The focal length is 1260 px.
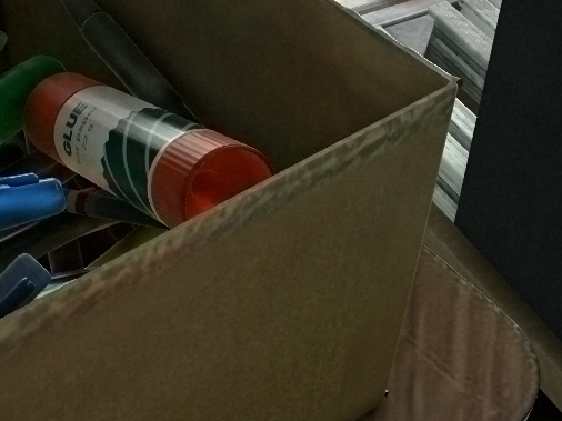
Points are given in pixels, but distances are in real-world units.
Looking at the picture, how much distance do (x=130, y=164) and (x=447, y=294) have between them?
116 millimetres

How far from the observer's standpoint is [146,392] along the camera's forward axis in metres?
0.256

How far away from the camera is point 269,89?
0.328 m

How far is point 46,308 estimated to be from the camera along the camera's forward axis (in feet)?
0.716

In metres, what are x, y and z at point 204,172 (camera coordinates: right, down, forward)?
(-0.019, -0.009, 0.316)

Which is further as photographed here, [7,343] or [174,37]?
[174,37]

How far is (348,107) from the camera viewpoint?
30.5 centimetres

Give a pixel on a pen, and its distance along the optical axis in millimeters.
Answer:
(134, 68), 357 millimeters

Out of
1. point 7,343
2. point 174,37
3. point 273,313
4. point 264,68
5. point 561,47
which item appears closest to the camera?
point 7,343

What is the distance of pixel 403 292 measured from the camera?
314 mm

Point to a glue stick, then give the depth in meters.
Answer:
[128,140], 0.319 meters

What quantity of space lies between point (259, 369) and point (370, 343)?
4.3 cm

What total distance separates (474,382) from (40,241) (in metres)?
0.127

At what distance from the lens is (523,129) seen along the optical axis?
61.1cm

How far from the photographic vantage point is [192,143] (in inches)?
11.83

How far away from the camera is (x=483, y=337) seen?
0.369 m

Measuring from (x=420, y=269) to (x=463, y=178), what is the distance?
0.291m

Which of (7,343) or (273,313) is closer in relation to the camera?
(7,343)

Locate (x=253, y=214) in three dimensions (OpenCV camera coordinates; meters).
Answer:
(-0.005, 0.001, 0.246)
